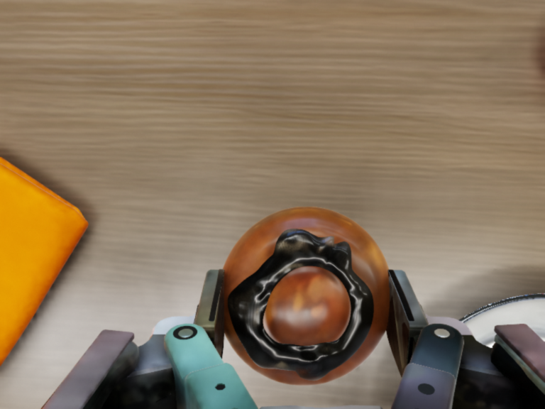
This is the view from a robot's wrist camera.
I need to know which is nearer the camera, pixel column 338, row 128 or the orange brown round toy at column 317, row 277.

The orange brown round toy at column 317, row 277.

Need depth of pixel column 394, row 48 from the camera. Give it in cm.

26.6 cm.

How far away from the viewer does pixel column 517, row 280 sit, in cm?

27.3 cm.

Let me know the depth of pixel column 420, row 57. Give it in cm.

26.6 cm.

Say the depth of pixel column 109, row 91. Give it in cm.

27.4 cm.

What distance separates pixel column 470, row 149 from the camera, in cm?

26.8 cm.

